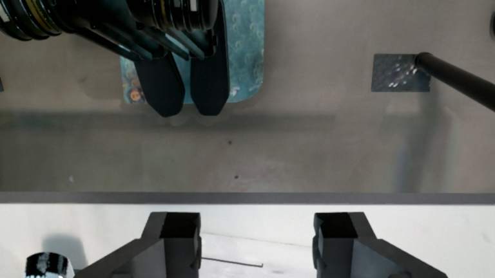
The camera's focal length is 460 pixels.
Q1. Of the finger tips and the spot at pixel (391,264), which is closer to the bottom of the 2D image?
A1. the spot at pixel (391,264)

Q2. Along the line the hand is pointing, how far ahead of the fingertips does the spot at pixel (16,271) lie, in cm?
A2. 23.6 centimetres

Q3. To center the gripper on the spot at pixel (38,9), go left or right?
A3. left

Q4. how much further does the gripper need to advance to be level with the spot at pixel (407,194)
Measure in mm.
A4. 258 millimetres

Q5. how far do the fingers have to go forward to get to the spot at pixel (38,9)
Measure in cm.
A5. 38.5 centimetres

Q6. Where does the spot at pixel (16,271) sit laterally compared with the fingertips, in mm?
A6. left 220 millimetres

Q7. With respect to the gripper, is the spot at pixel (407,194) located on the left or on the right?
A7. right

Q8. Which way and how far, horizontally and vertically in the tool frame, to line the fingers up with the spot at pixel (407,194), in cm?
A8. right 14.6 centimetres; down 12.0 centimetres

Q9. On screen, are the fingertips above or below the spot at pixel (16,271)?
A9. above

